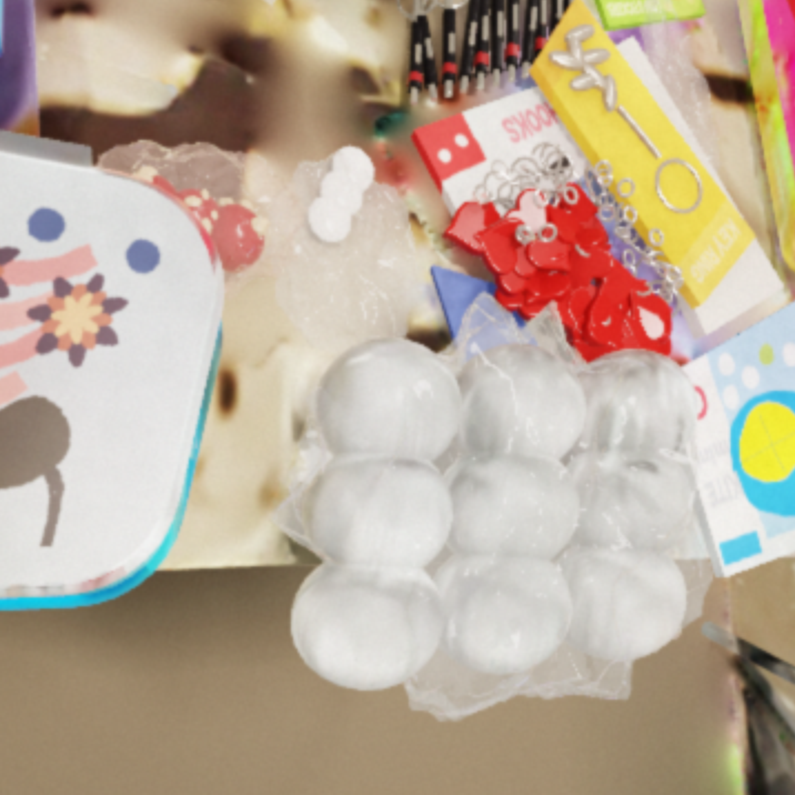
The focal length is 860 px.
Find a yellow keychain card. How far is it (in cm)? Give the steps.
Pixel: (582, 78)
Endpoints: (550, 37), (725, 275)
Apparent size = √((725 − 550)² + (275 − 37)²) = 295 px
True size ≈ 16.1 cm
Depth = focal length × true size ÷ apparent size = 860 × 16.1 ÷ 295 = 46.9 cm
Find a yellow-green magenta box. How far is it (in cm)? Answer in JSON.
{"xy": [776, 138], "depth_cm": 51.0}
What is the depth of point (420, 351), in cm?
37.1
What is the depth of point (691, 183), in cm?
48.1
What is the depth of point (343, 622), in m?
0.348
